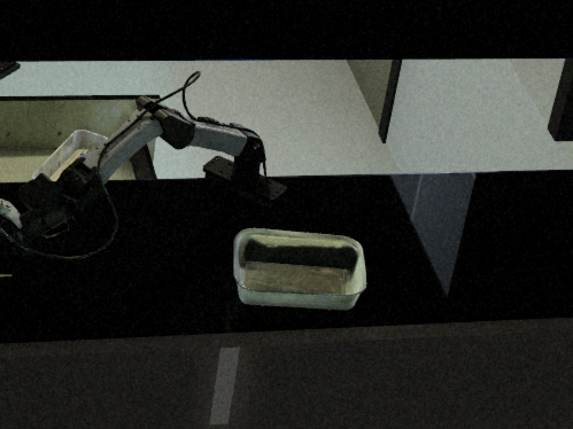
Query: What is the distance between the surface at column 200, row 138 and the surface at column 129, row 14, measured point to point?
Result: roughly 0.74 m
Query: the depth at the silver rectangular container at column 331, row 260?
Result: roughly 4.09 m
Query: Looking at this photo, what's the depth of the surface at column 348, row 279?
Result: roughly 4.07 m
